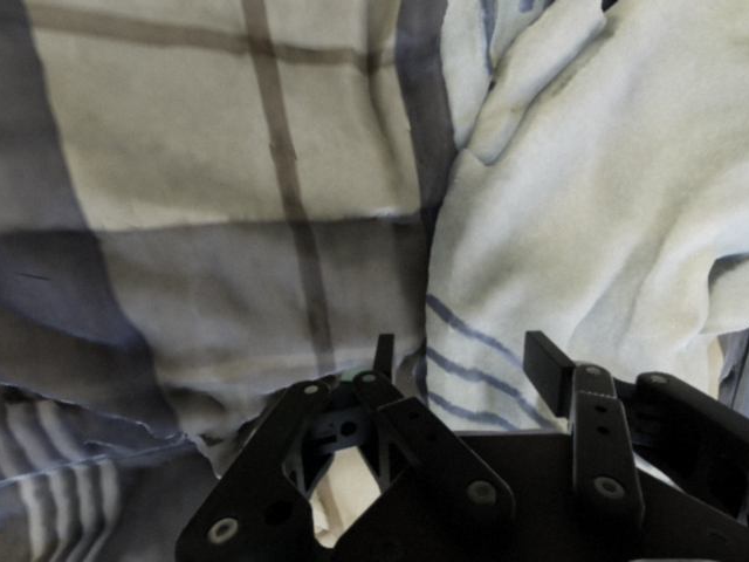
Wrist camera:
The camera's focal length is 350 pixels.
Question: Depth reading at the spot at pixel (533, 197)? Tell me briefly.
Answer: Looks like 18.6 cm.

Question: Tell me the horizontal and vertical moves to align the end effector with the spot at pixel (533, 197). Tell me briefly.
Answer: About 4.4 cm to the right and 7.0 cm up.

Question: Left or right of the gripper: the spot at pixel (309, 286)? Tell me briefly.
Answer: For the spot at pixel (309, 286), it's left.

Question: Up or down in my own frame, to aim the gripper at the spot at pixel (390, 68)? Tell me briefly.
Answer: It's up.

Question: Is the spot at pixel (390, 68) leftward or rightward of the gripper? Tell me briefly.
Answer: The answer is left.

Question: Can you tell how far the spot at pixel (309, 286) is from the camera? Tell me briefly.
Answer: I'd estimate 17.5 cm.

